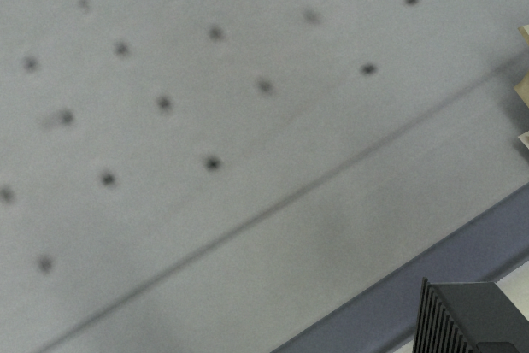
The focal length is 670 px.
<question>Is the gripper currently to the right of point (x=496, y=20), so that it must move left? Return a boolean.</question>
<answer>false</answer>
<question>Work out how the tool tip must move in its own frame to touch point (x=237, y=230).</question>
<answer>Shift 2.3 cm right, 6.0 cm down and 15.6 cm forward.</answer>
